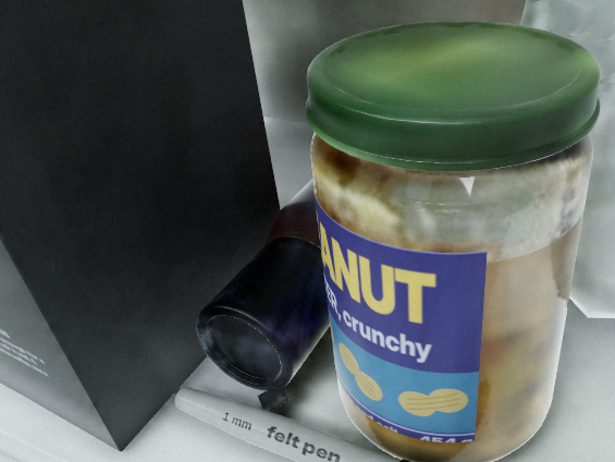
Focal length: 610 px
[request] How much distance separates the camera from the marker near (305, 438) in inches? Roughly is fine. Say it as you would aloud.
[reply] Eight inches
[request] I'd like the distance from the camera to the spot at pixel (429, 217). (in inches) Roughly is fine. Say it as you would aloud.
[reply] Six inches
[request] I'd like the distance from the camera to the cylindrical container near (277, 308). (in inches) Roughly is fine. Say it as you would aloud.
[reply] Eight inches
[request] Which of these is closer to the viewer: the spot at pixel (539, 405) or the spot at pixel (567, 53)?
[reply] The spot at pixel (567, 53)
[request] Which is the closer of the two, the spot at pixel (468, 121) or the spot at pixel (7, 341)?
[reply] The spot at pixel (468, 121)
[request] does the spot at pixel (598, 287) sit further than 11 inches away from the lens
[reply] Nope
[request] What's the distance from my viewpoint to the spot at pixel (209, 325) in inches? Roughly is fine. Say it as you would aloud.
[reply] Nine inches
